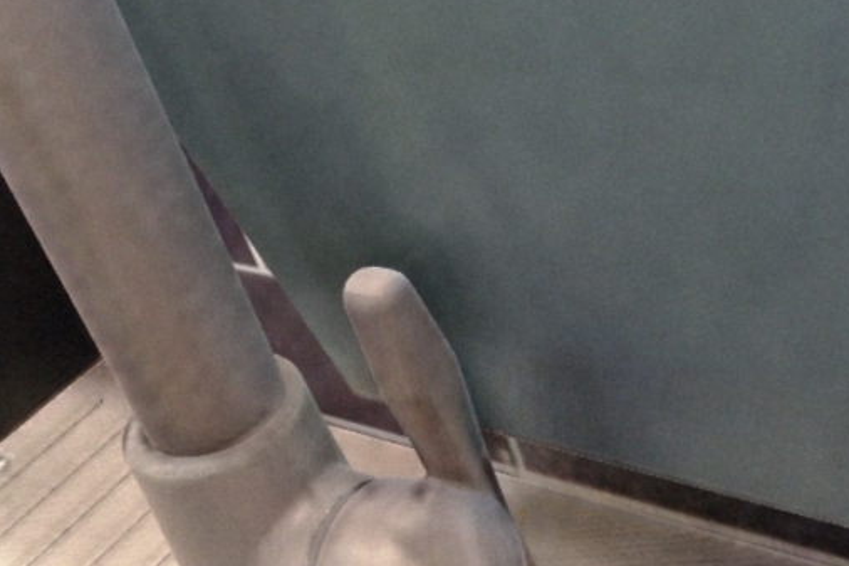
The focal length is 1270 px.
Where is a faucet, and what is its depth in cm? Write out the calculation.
Location: (54, 32)
Edge pixels: (35, 235), (189, 165)
Size in pixels = sqrt((189 - 35)^2 + (235 - 165)^2) = 169 px
Physical size ≈ 2.5 cm
Distance from the camera = focal length * physical size / size in pixels = 1270 * 2.5 / 169 = 18.8 cm
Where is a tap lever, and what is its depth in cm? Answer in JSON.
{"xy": [433, 548], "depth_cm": 20.9}
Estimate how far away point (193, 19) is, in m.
0.202
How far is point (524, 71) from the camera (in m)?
0.170
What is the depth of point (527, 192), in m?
0.188
